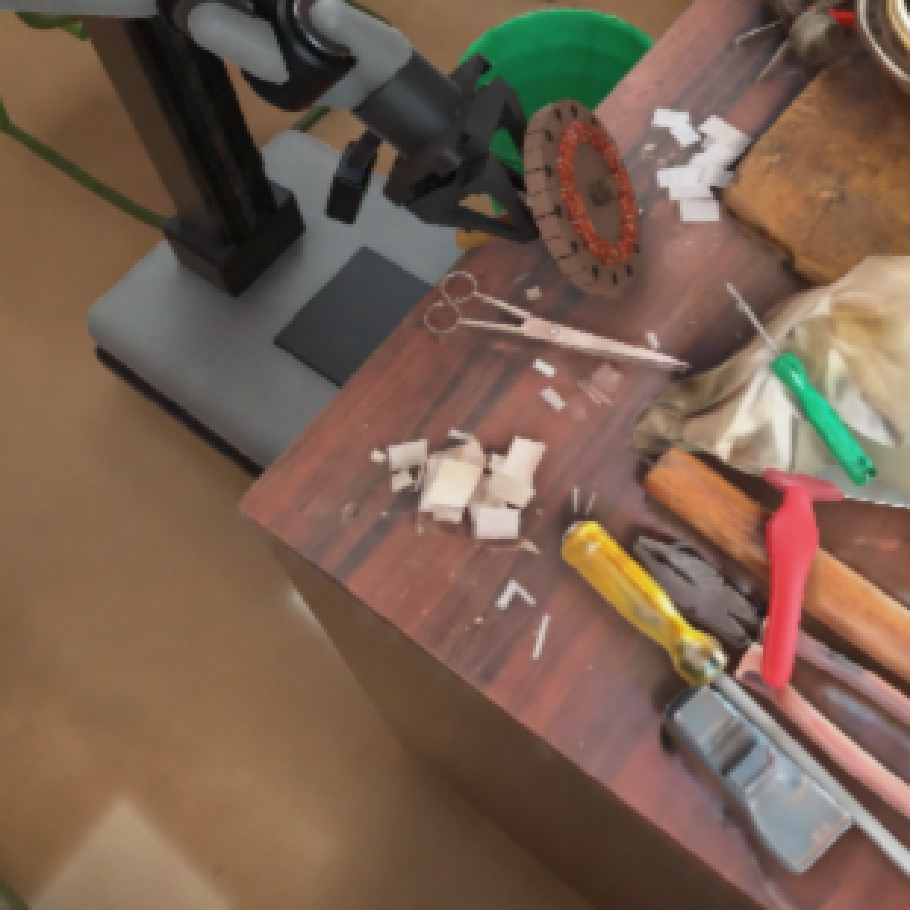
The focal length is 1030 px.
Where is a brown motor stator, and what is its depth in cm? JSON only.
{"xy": [575, 213], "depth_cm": 64.4}
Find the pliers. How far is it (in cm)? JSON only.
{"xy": [708, 608], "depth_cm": 58.2}
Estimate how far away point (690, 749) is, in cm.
54.9
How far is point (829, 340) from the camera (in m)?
0.591
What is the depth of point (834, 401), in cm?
59.3
